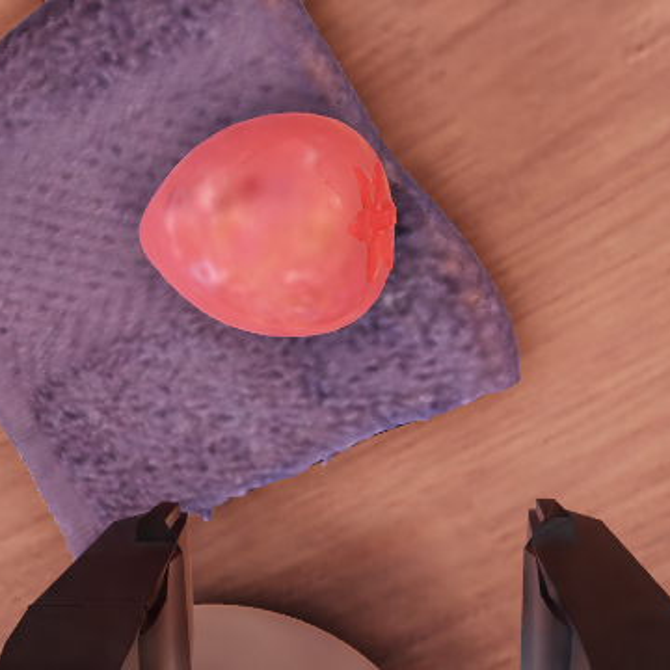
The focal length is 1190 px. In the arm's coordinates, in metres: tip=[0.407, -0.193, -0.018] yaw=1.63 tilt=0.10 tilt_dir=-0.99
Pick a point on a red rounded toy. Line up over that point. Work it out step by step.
Red rounded toy: at (244, 200)
Spot straight below the gripper: (391, 413)
Gap right in the picture ≈ -0.022 m
Gap up in the picture ≈ 0.051 m
Picture right, in the arm's axes = (cos(yaw), sin(yaw)) = (cos(1.63), sin(1.63)) = (-0.059, 0.998)
Picture up, in the arm's axes = (-sin(yaw), cos(yaw)) = (-0.998, -0.059)
Move = gap right × picture right + gap up × picture up = -0.022 × (-0.059, 0.998) + 0.051 × (-0.998, -0.059) = (-0.050, -0.025) m
New position = tip + move = (0.407, -0.193) + (-0.050, -0.025) = (0.357, -0.218) m
Length of the move = √((-0.050)² + (-0.025)²) = 0.056 m
Lined up to begin with (within 0.02 m)? 0.056 ≥ 0.02, so no
